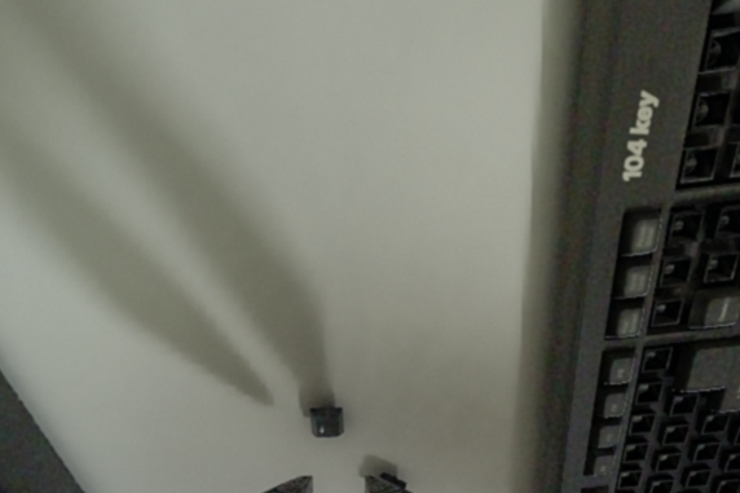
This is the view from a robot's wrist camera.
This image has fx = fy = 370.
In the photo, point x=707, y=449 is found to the right of the gripper.
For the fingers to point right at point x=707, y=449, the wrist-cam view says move up.
